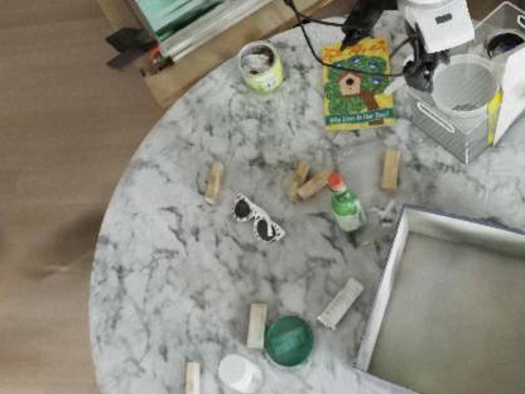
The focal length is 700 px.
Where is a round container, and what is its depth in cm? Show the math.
Pixel: (274, 71)
Edges: (248, 43), (272, 89)
Span in pixels = sqrt((272 - 248)^2 + (89 - 43)^2) = 52 px
Physical span: about 10.4 cm
Distance from the camera = focal length * physical span / span in pixels = 700 * 10.4 / 52 = 140.0 cm
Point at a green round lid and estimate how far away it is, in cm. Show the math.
Pixel: (290, 351)
Edges: (271, 359), (307, 323)
Span in pixels = sqrt((307 - 271)^2 + (359 - 323)^2) = 51 px
Physical span: about 8.6 cm
Distance from the camera = focal length * physical span / span in pixels = 700 * 8.6 / 51 = 118.0 cm
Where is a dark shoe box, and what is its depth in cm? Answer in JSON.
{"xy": [480, 344], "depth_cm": 111.6}
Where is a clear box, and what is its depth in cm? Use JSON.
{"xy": [420, 101], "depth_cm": 119.5}
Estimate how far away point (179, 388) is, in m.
1.202
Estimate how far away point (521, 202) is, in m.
1.201
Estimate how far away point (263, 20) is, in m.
1.540
